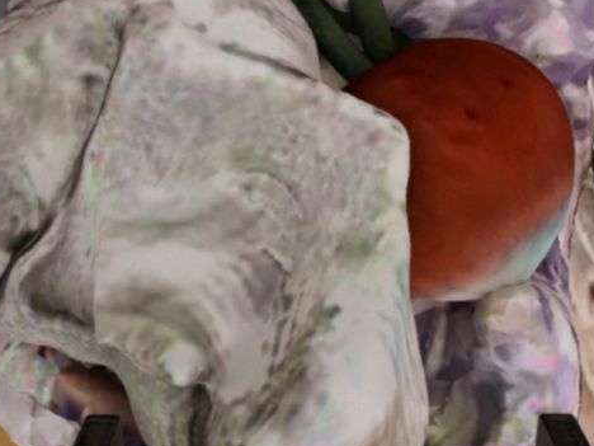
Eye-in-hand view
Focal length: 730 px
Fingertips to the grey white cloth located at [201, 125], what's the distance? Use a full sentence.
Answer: The straight-line distance between the gripper tips and the grey white cloth located at [201, 125] is 2.9 inches.
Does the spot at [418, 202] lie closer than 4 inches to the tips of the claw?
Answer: yes
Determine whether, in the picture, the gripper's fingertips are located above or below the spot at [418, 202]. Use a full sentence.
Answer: The gripper's fingertips appear below the spot at [418, 202] in the picture.
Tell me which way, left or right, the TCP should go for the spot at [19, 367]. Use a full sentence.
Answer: Relative to my fingers, the spot at [19, 367] is on my left.
